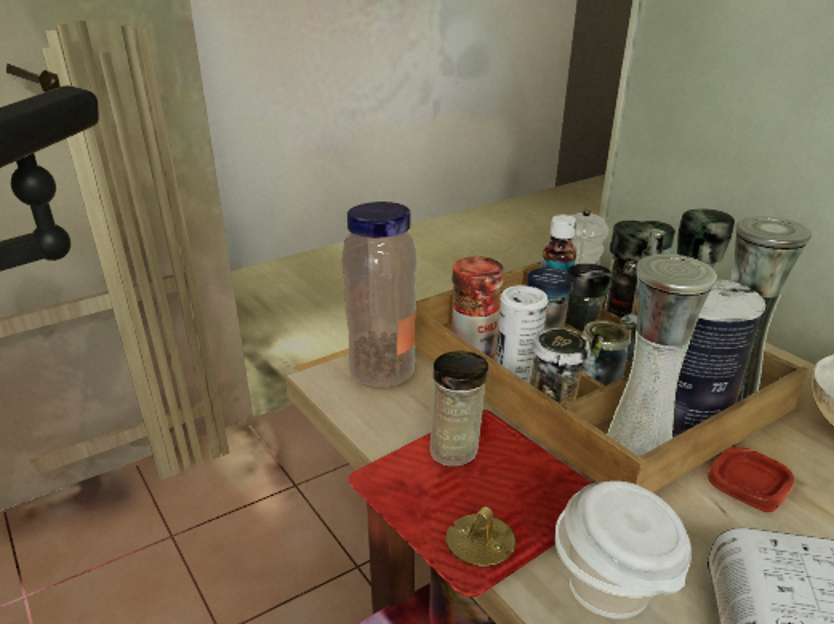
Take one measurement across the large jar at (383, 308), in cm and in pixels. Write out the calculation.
Actual size ~ 7.6 cm
Edge pixels: (345, 311), (416, 307)
Apparent size = sqrt((416 - 345)**2 + (311 - 307)**2) = 71 px
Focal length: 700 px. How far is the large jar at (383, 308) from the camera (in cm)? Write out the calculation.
Depth = focal length * actual size / apparent size = 700 * 7.6 / 71 = 74.9 cm
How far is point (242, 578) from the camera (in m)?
1.71
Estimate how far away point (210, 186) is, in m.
1.82
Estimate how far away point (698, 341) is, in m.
0.63
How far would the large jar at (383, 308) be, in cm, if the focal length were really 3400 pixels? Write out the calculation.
Depth = focal length * actual size / apparent size = 3400 * 7.6 / 71 = 363.9 cm
